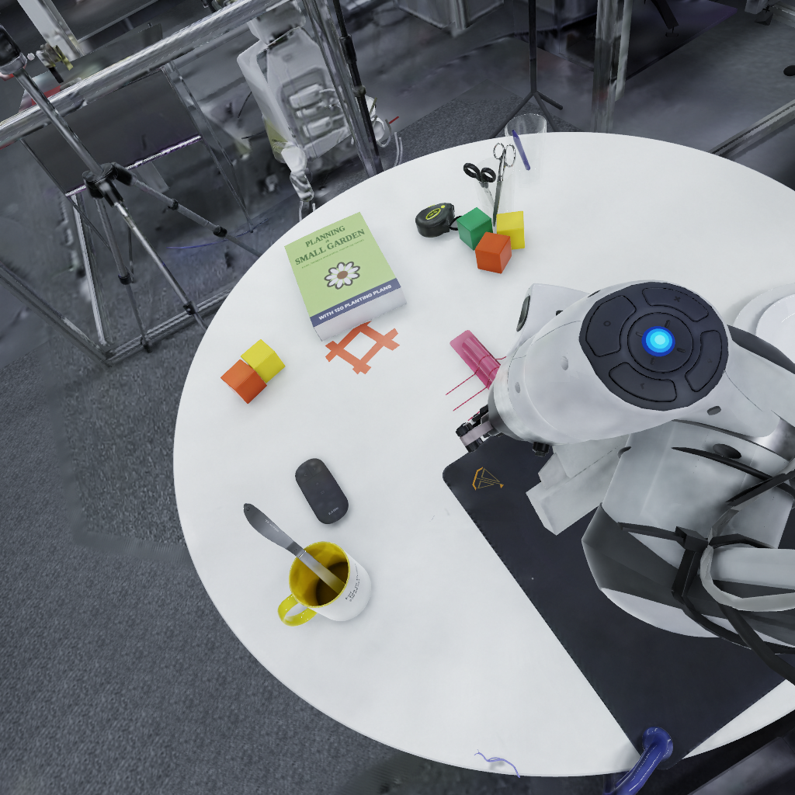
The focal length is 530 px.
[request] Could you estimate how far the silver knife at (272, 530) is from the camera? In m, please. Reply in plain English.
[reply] Somewhere near 0.661 m.
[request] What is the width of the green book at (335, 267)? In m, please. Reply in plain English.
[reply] Something like 0.176 m.
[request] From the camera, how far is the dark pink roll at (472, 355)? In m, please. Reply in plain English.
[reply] 0.868 m, roughly.
